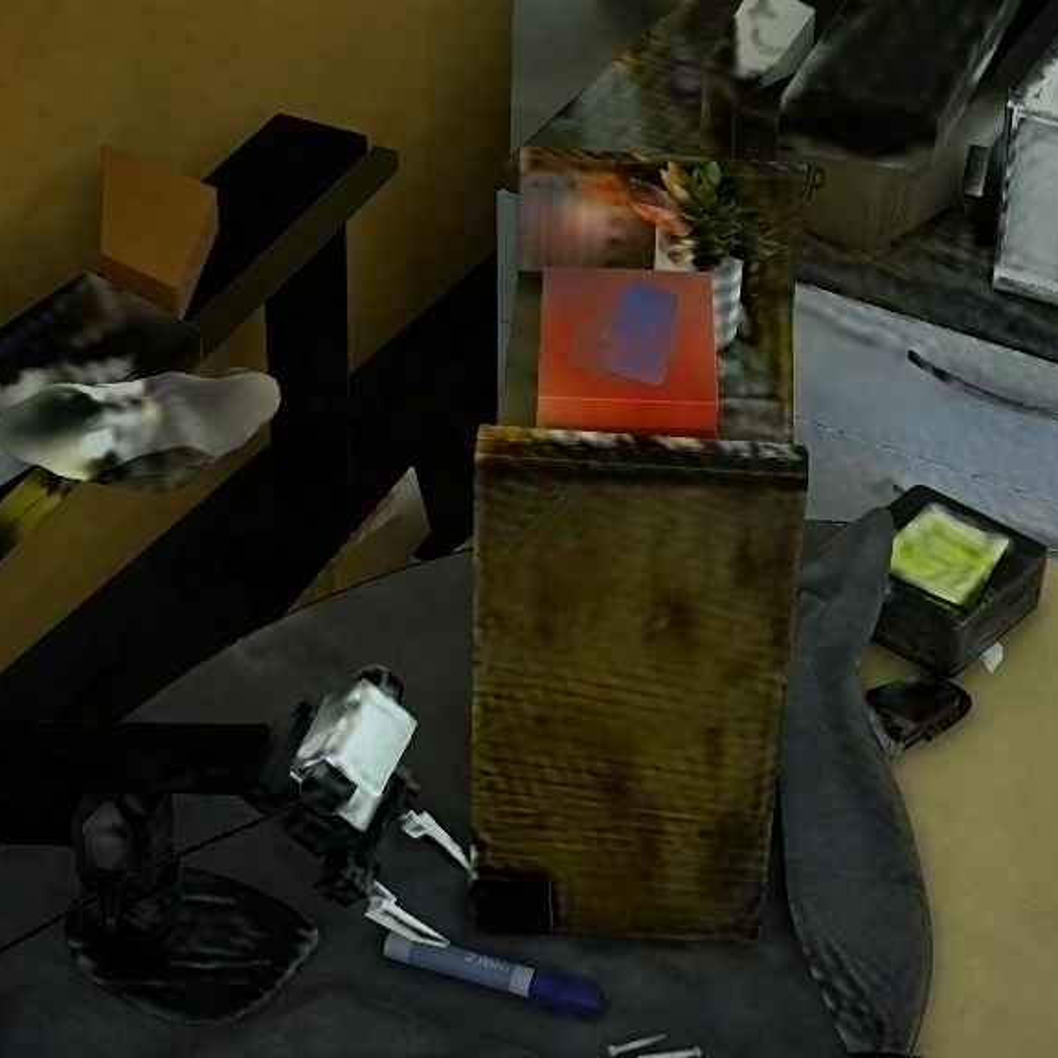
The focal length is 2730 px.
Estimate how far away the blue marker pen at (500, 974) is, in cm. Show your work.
Actual span ~ 13.3 cm
Endpoints: (386, 944), (602, 1002)
Span in pixels = sqrt((602 - 386)**2 + (1002 - 944)**2) = 224 px
Depth = focal length * actual span / span in pixels = 2730 * 13.3 / 224 = 162.1 cm
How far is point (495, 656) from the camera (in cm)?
149.0
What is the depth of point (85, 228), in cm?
257.7
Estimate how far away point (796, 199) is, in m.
1.653
